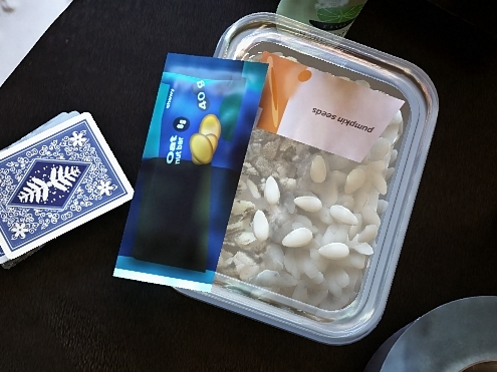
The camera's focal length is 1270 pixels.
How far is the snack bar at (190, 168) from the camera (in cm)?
77.4
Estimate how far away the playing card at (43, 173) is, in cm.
79.5
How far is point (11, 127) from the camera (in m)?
0.800
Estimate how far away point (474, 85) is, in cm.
85.5
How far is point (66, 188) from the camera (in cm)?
78.0
